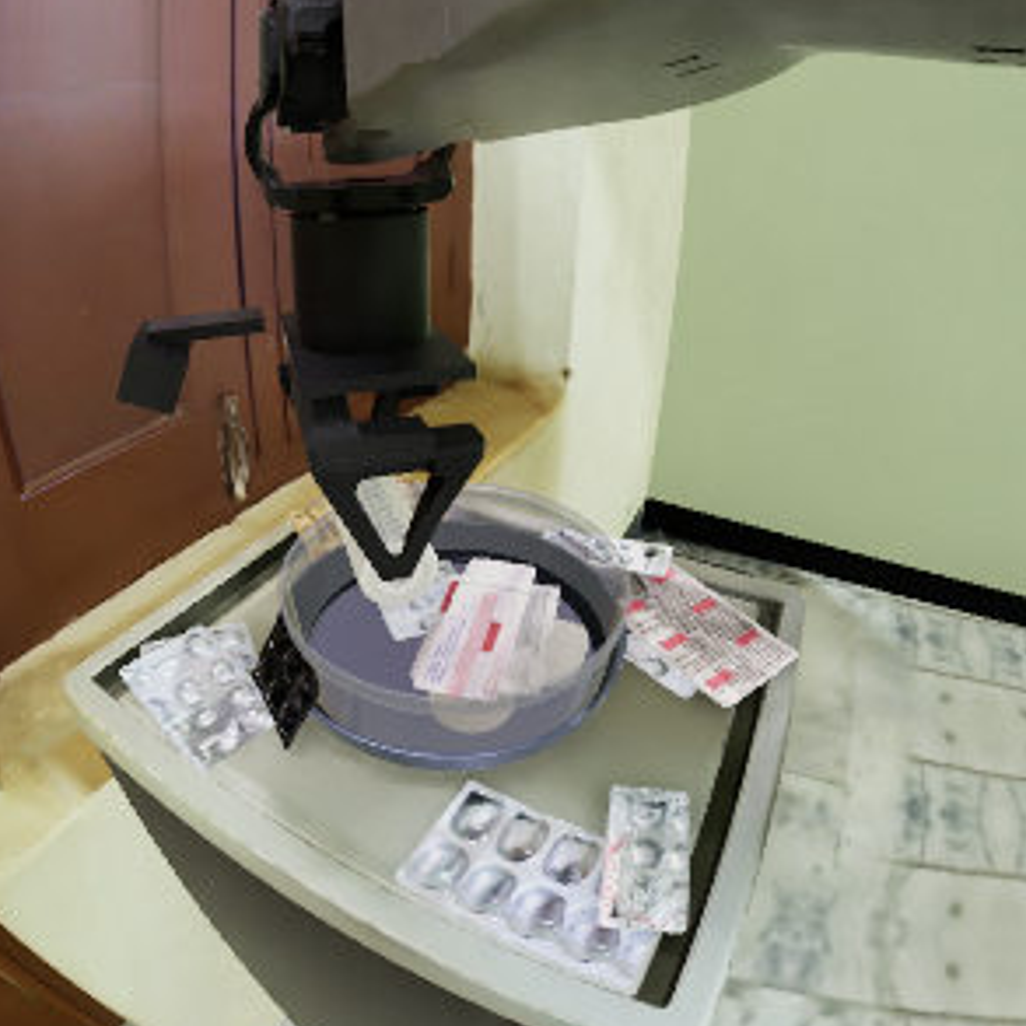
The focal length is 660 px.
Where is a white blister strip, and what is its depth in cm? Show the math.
Location: (498, 597)
Opposite edges: (445, 618), (514, 641)
Size in pixels = √((514 - 445)² + (641 - 618)²) = 73 px
Actual size ≈ 4.1 cm
Depth = focal length × actual size / size in pixels = 660 × 4.1 / 73 = 37.1 cm
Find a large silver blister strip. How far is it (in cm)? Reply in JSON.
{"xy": [551, 873], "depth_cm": 23.7}
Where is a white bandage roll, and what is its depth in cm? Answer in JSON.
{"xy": [376, 590], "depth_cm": 28.3}
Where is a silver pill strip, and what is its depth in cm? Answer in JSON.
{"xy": [190, 712], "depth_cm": 30.3}
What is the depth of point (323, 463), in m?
0.228
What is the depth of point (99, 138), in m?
0.437
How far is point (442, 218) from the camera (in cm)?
92.1
